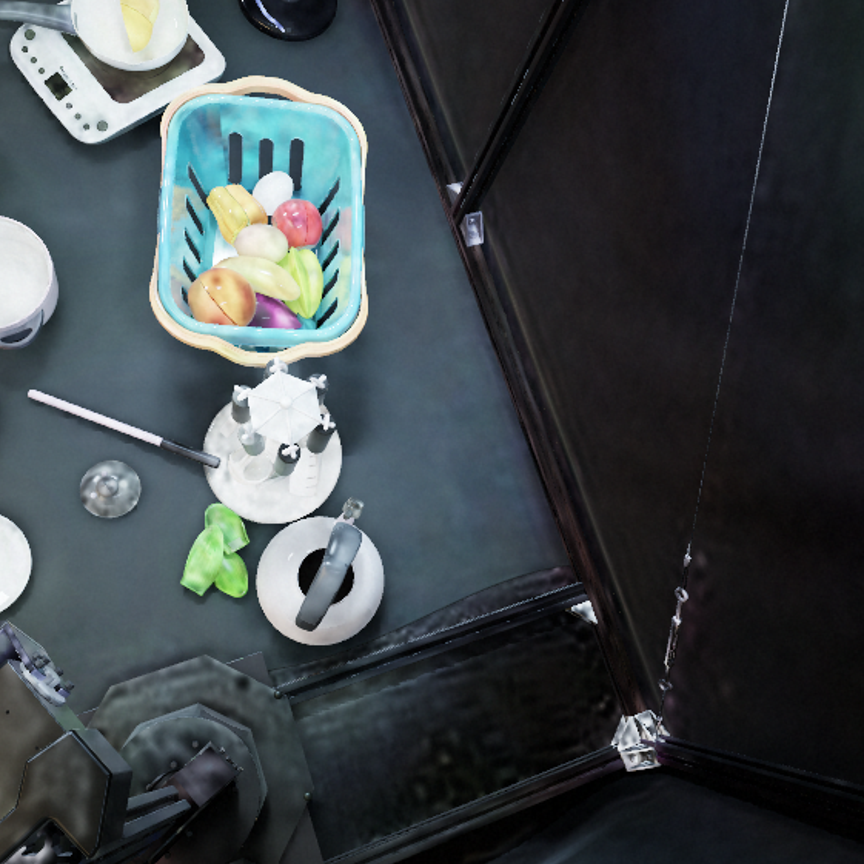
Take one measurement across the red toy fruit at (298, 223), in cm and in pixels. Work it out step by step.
Actual span ≈ 5.5 cm
Opposite edges: (285, 201), (314, 247)
Apparent span = √((314 − 285)² + (247 − 201)²) = 54 px
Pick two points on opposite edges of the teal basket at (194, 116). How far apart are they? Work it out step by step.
Actual span ≈ 18.7 cm
Opposite edges: (157, 221), (364, 221)
Apparent span = 364 − 157 = 207 px
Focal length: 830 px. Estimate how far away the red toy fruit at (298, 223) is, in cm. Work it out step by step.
Distance from the camera = focal length × actual span ÷ apparent span = 830 × 5.5 ÷ 54 = 84.5 cm
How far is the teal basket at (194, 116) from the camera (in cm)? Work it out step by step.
Distance from the camera = focal length × actual span ÷ apparent span = 830 × 18.7 ÷ 207 = 75.0 cm
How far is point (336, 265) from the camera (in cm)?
83.4
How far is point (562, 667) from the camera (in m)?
0.860
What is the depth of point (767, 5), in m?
0.461
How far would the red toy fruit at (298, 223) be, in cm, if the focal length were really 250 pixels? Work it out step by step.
Distance from the camera = focal length × actual span ÷ apparent span = 250 × 5.5 ÷ 54 = 25.5 cm
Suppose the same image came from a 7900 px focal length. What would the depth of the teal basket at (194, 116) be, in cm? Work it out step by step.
Distance from the camera = focal length × actual span ÷ apparent span = 7900 × 18.7 ÷ 207 = 713.7 cm
